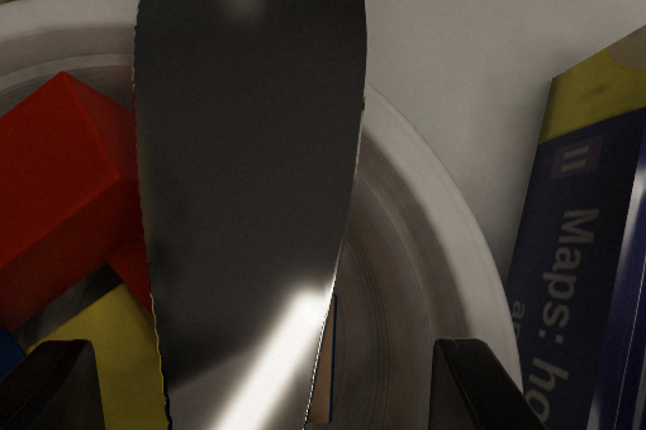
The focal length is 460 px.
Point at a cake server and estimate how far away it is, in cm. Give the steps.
Pixel: (226, 148)
Edges: (136, 173), (355, 173)
Apparent span = 355 - 136 = 219 px
Actual span ≈ 3.7 cm
Distance = focal length * actual span / apparent span = 460 * 3.7 / 219 = 7.8 cm
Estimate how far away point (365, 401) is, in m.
0.117
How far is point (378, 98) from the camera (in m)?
0.089
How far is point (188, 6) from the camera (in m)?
0.091
